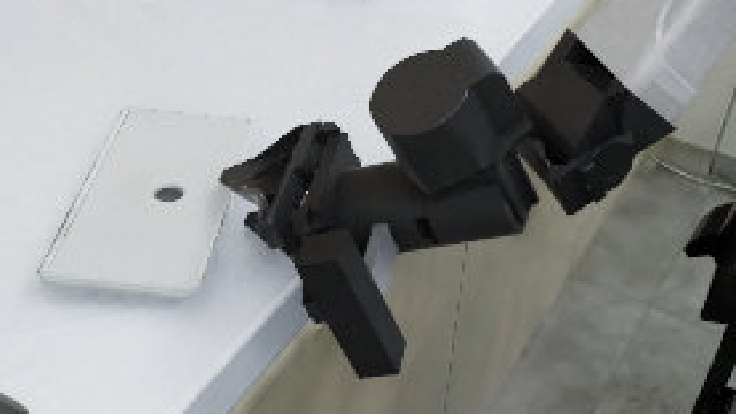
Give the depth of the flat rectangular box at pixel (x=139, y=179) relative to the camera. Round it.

It's about 72 centimeters away.

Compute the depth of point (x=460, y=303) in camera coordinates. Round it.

Somewhere near 112 centimeters.

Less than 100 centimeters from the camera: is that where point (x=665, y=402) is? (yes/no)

No.

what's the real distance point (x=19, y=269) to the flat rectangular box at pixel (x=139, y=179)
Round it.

Roughly 10 centimeters in a straight line.

